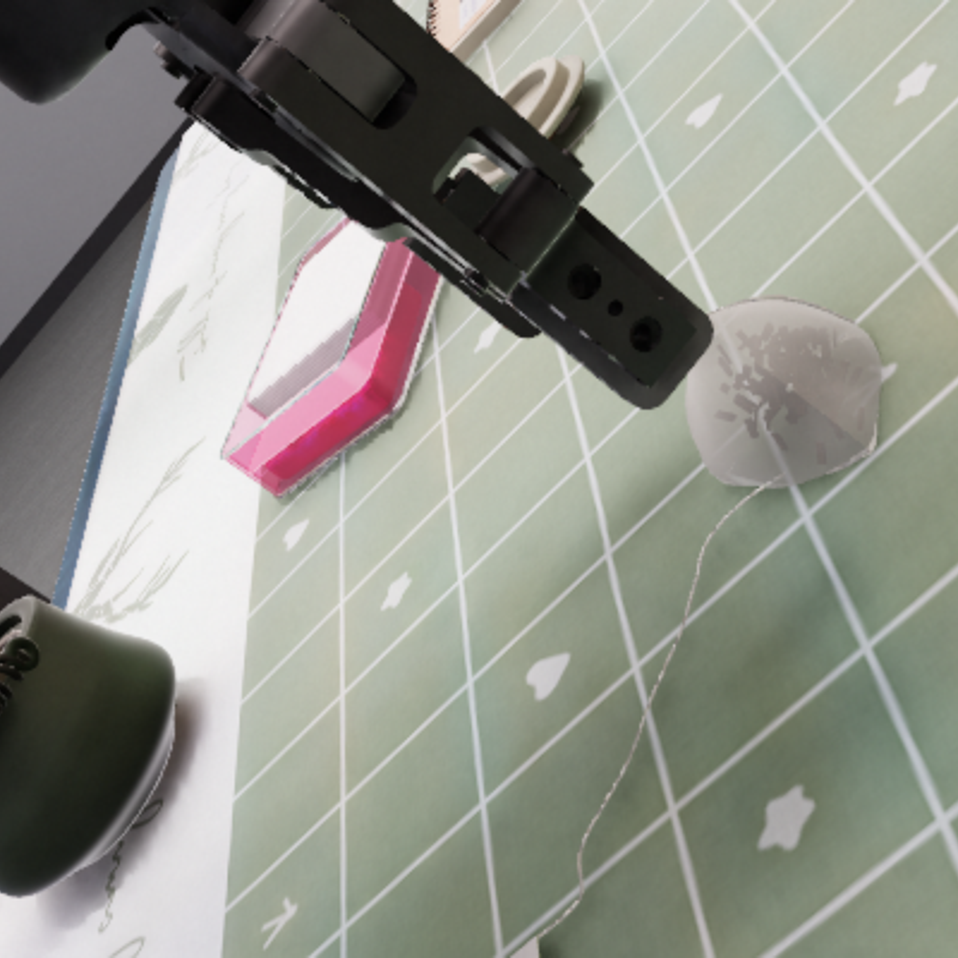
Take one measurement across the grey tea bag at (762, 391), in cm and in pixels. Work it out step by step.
Real span ≈ 4.1 cm
Edges: (687, 391), (881, 391)
Apparent span = 881 − 687 = 194 px
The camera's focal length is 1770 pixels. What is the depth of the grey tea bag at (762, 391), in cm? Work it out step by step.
Depth = focal length × real span / apparent span = 1770 × 4.1 / 194 = 37.4 cm
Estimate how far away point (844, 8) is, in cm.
51.0
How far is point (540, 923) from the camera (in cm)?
36.0
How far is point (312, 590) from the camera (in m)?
0.575
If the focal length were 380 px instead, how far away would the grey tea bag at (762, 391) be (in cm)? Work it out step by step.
Depth = focal length × real span / apparent span = 380 × 4.1 / 194 = 8.0 cm
